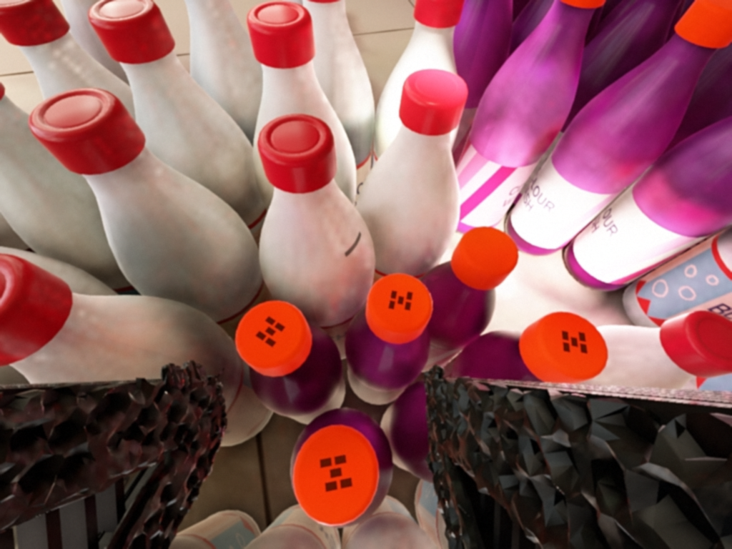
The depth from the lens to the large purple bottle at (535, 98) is 222mm.
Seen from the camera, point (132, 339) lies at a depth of 115mm.
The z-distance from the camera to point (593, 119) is 232mm.
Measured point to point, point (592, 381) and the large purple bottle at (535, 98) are 192mm apart.
